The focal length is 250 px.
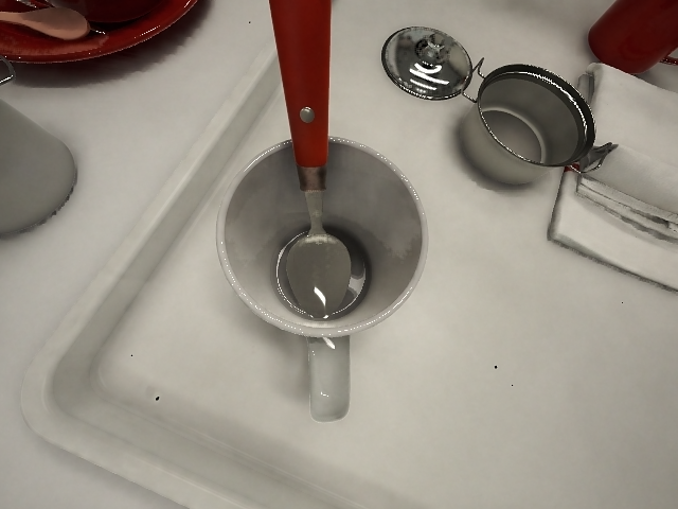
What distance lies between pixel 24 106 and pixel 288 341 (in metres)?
0.291

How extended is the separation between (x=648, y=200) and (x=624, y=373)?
0.471 ft

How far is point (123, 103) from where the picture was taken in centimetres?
21.2

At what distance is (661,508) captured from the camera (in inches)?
6.59

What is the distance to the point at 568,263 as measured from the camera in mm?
206

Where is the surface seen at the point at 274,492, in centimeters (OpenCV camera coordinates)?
(-3.6, 13.4, 13.8)

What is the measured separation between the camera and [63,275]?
17.3 cm

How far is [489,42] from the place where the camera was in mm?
265

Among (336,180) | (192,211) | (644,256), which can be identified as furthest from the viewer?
(644,256)

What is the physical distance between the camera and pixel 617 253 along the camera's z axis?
0.206m

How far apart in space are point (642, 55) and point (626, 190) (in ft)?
0.566

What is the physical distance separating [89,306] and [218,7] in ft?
0.993

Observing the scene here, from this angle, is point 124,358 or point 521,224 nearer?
point 124,358

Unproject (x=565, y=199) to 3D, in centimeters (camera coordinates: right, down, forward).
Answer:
(19.8, -4.8, 21.4)

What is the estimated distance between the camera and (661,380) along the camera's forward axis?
0.190m

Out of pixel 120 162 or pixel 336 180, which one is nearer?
pixel 336 180

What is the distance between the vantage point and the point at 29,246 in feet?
0.575
